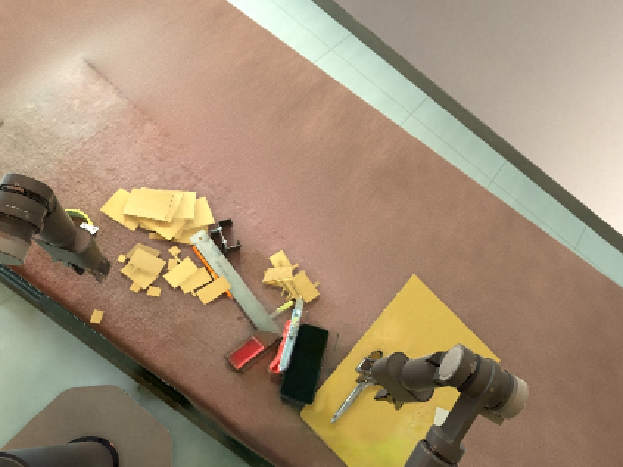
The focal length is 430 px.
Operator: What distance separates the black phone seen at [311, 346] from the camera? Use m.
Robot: around 0.931 meters
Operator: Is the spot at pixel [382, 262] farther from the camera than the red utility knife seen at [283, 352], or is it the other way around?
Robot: the spot at pixel [382, 262]
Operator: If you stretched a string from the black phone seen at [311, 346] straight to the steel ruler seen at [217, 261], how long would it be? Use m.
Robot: around 0.283 meters
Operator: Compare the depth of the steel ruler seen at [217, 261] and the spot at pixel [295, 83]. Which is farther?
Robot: the spot at pixel [295, 83]
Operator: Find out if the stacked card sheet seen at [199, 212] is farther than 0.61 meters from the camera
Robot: yes
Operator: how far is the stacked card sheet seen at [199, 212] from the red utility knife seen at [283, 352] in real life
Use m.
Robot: around 0.375 meters
